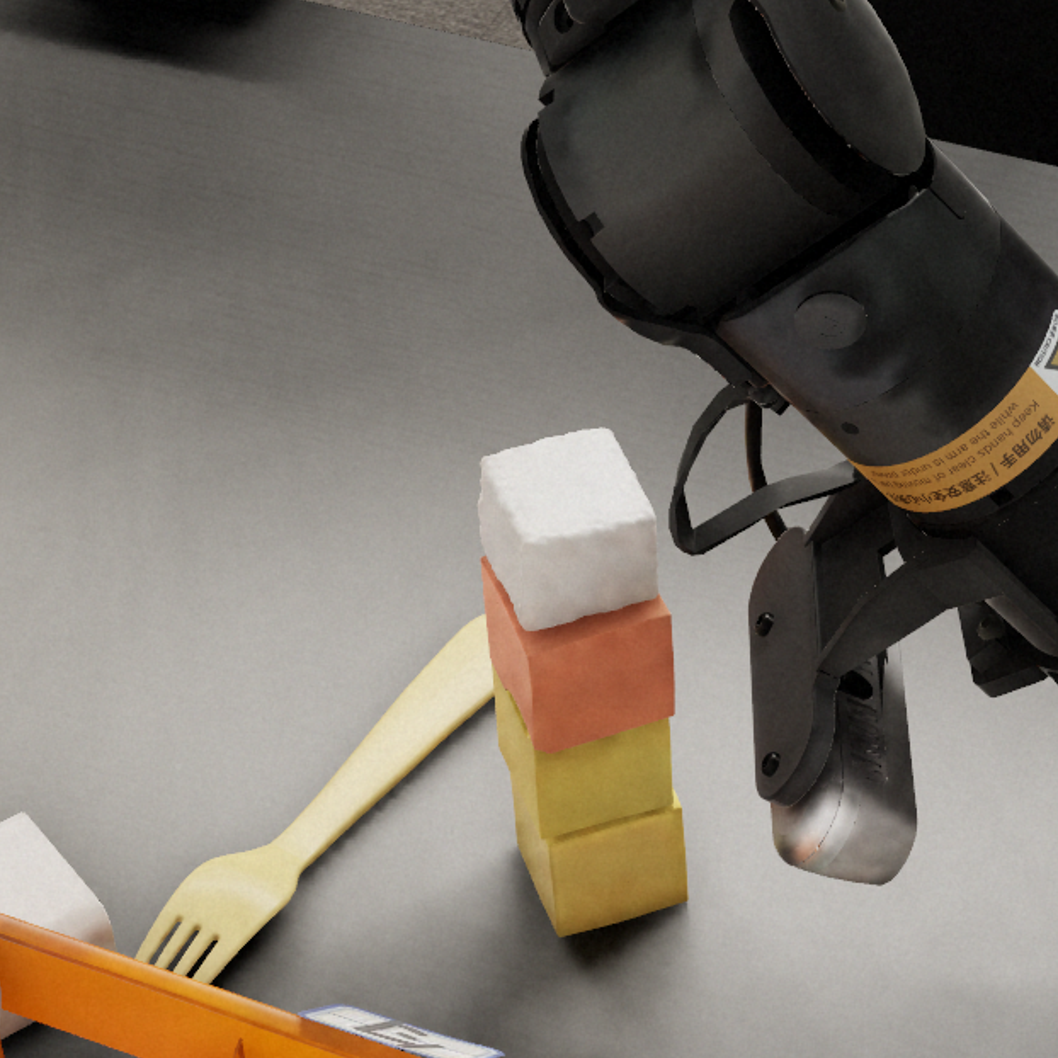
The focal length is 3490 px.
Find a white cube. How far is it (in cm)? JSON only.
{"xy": [585, 526], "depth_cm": 76.6}
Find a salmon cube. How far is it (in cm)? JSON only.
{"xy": [555, 677], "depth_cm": 78.3}
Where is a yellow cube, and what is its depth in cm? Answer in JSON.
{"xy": [574, 893], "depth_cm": 84.0}
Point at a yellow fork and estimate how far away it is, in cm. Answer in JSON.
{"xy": [434, 698], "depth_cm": 90.1}
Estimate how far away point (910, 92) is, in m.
0.679
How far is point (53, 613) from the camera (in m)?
0.939
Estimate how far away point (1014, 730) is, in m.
0.893
